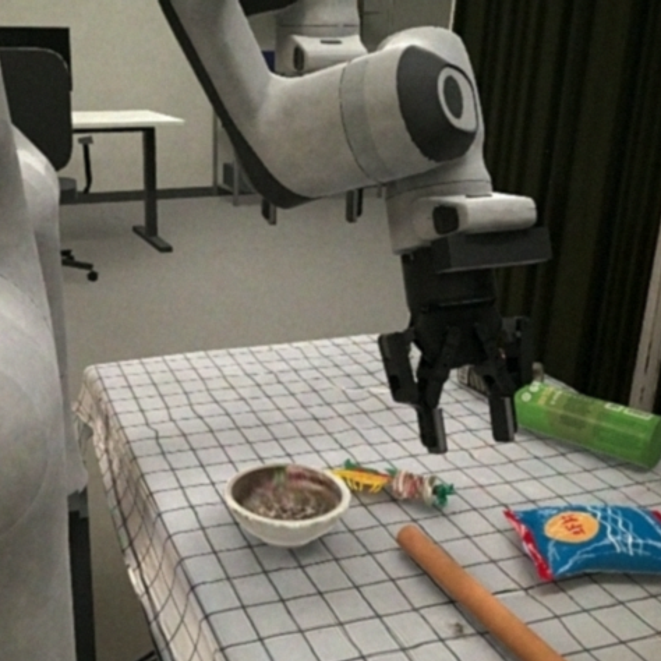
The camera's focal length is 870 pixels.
Quick check: width of the bowl in centimetres?
12.5 centimetres
Along the viewing direction, how far away is the wooden stick in centimetres?
76.0 centimetres
Along the viewing direction, how far away is the bowl in centimetres?
96.6 centimetres
please estimate depth for the green chips can near column 544, row 417
Answer in centimetres.
114.3 centimetres
